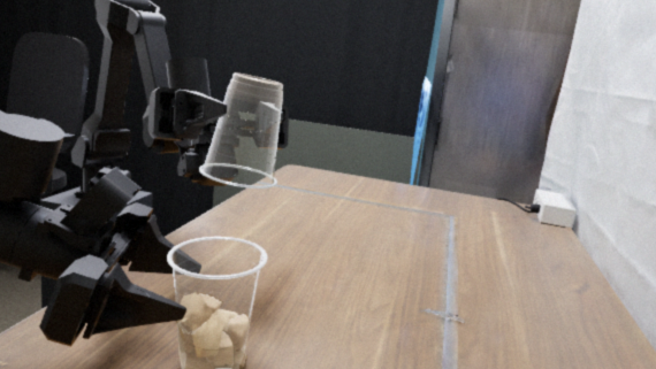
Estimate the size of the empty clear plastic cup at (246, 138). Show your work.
Actual size ~ 12.7 cm
Opposite edges: (235, 186), (262, 78)
Size in pixels = sqrt((262 - 235)**2 + (186 - 78)**2) = 111 px
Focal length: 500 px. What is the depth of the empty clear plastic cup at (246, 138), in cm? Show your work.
Depth = focal length * actual size / size in pixels = 500 * 12.7 / 111 = 57.2 cm
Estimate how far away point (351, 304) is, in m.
0.673
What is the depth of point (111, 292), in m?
0.413
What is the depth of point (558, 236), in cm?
105.5
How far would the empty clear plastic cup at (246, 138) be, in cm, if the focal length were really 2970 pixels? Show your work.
Depth = focal length * actual size / size in pixels = 2970 * 12.7 / 111 = 339.8 cm
